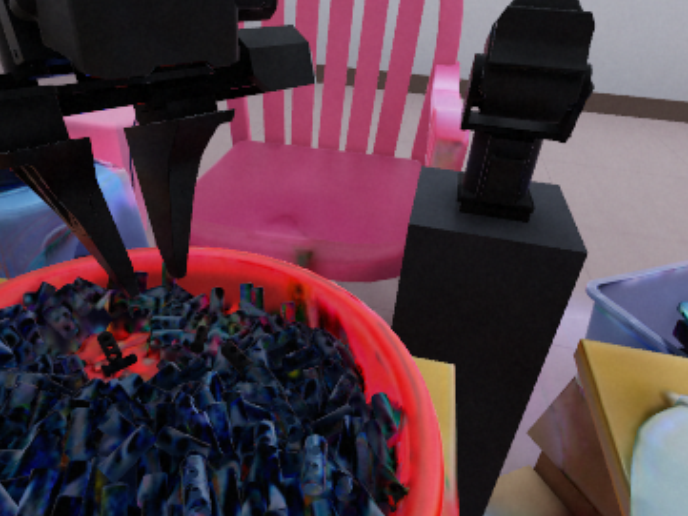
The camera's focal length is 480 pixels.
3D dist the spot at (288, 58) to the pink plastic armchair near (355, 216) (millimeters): 579
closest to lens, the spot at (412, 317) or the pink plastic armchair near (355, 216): spot at (412, 317)
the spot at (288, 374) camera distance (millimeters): 227
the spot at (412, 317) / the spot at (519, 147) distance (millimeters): 175
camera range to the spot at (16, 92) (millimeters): 145
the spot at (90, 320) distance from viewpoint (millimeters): 258
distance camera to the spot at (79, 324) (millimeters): 251
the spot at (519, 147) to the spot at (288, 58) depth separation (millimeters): 186
